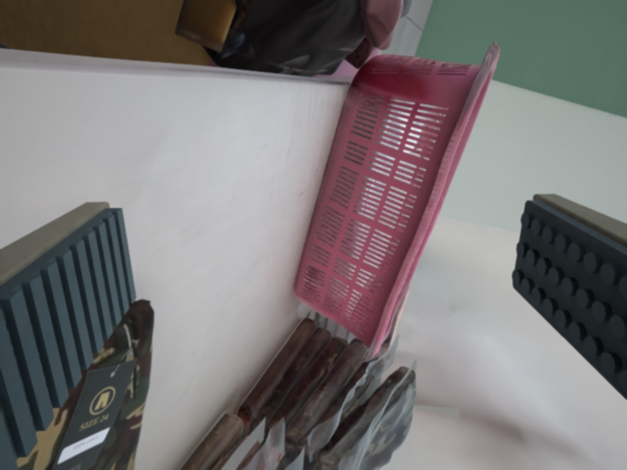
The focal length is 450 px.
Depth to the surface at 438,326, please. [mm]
1335

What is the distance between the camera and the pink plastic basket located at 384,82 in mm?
618

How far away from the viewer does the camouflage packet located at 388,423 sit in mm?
827

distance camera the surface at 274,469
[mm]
659

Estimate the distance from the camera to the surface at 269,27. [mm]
458

